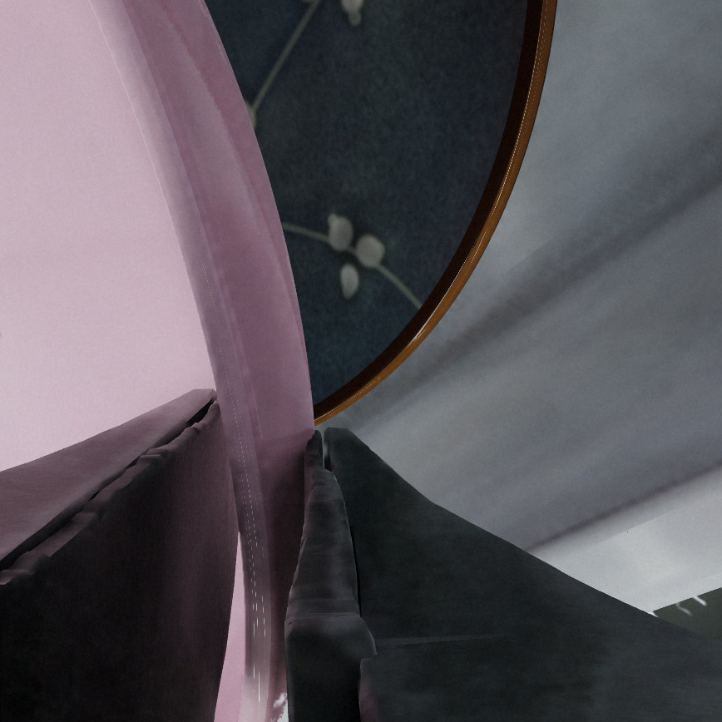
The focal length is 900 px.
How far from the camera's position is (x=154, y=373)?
0.13 m

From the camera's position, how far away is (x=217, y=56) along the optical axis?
79mm

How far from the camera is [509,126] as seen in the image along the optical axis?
0.13 m

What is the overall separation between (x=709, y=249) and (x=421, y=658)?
17.5 centimetres

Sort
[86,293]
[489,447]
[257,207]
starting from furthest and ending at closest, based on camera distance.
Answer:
[489,447] > [86,293] > [257,207]

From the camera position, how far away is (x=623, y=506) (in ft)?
0.43

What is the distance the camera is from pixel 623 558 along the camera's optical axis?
134mm

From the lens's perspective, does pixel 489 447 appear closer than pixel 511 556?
No

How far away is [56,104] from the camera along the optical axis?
119 mm

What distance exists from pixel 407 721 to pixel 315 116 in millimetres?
154

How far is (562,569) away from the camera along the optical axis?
0.459 feet

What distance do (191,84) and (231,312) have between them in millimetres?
19

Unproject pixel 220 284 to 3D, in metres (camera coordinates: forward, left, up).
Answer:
(0.071, 0.011, 0.006)

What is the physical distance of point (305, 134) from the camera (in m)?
0.17

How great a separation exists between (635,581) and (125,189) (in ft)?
0.30

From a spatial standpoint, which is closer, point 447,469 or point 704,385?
point 704,385

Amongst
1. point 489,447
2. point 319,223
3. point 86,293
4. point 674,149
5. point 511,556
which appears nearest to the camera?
point 511,556

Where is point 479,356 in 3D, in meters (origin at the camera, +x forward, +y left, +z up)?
(0.258, -0.034, 0.001)

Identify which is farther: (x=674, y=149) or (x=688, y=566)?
(x=674, y=149)

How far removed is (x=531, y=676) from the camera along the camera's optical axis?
0.03 meters

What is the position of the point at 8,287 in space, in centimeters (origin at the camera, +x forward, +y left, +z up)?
(14.0, 5.5, 1.2)

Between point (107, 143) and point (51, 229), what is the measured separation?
2.0 cm

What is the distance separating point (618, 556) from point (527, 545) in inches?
0.62
